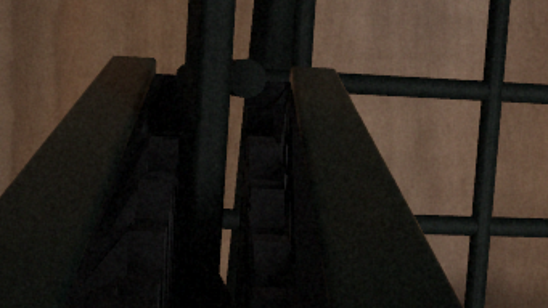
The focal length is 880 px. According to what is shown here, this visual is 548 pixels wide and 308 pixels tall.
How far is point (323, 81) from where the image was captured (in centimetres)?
7.6

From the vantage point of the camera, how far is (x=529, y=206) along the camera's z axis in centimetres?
26.9

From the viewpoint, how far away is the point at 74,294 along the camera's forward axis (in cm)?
4.1

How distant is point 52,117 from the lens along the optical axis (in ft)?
0.798

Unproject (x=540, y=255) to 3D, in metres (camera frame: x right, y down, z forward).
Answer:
(0.081, 0.031, 0.272)

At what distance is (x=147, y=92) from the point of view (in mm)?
73

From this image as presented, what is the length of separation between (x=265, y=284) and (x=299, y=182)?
0.010m

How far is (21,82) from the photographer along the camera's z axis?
24.1cm

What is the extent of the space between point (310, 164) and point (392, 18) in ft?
0.672

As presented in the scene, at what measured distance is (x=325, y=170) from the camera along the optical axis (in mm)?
57

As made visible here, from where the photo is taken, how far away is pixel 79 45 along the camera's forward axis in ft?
0.795

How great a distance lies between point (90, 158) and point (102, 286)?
0.014 m

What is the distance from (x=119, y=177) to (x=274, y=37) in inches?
2.97

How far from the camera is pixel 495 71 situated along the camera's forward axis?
12.1cm

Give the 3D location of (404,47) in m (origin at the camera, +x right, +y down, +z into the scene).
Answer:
(0.038, -0.031, 0.258)

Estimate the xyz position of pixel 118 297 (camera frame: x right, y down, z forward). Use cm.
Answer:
(-0.7, 0.7, 4.2)
